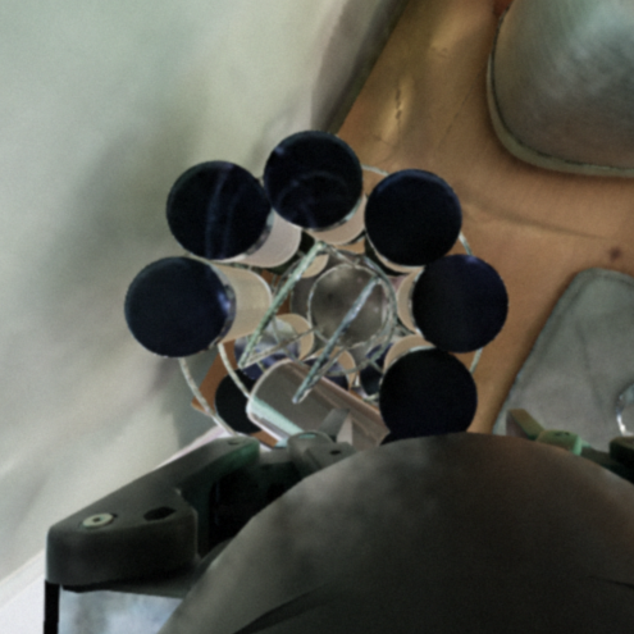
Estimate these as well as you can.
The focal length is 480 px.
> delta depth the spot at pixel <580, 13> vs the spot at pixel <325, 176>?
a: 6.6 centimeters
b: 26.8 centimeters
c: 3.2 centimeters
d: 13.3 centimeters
c
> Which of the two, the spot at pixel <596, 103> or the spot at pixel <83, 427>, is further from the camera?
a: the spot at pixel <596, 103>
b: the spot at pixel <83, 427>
b
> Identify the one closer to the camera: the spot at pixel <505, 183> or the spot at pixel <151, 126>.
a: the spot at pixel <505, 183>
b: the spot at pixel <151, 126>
b
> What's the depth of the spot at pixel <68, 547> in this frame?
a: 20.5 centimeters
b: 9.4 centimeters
b
